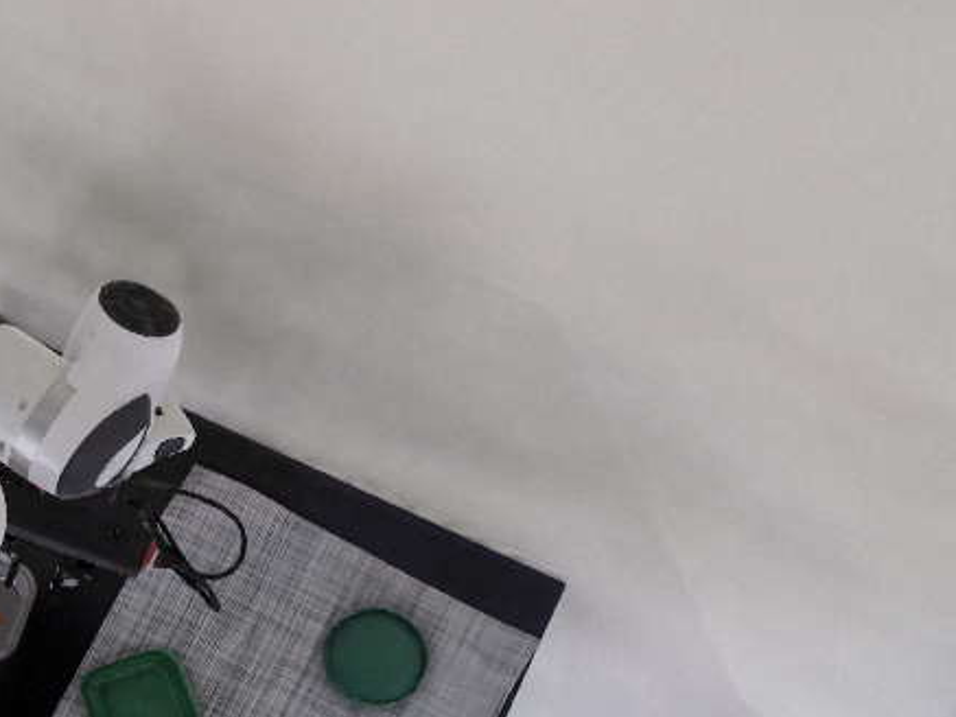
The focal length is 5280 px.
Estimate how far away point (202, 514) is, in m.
4.541
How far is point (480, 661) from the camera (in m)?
4.505
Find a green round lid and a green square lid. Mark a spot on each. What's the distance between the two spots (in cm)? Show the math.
Green round lid: pixel (372, 667), depth ≈ 449.8 cm
Green square lid: pixel (119, 702), depth ≈ 447.9 cm
Difference across the image ≈ 21.9 cm
Depth difference = 449.8 - 447.9 = 1.9 cm
Total distance = √(difference across the image² + depth difference²) = √(21.9² + 1.9²) = 22.0 cm
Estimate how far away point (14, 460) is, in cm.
414.3
